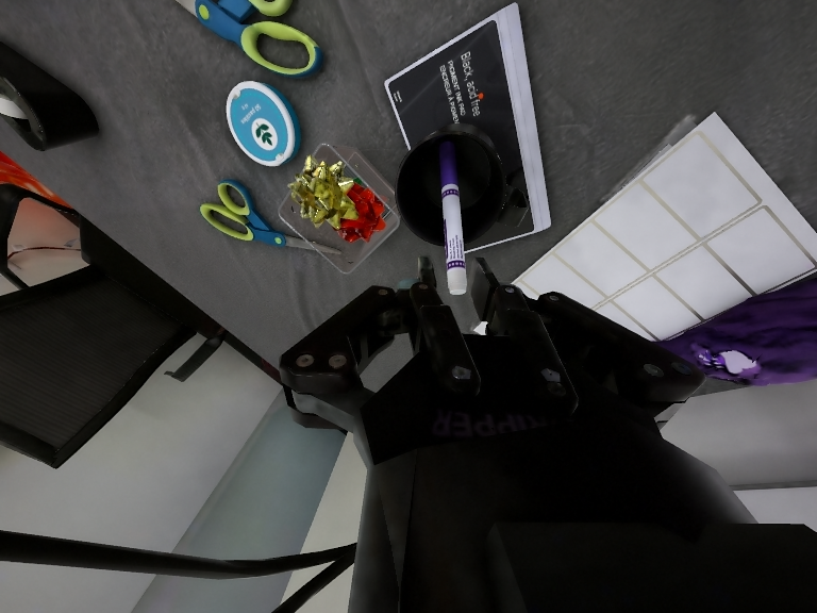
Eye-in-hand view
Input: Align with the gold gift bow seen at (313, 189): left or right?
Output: left
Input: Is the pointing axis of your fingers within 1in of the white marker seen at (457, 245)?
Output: yes
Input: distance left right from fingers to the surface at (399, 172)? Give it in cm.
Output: left 3.2cm
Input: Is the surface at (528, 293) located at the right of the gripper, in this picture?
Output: yes
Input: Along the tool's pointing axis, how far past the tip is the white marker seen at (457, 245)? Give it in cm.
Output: 4.7cm
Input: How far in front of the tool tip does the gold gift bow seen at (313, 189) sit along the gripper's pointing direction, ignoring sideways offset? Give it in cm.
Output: 11.3cm
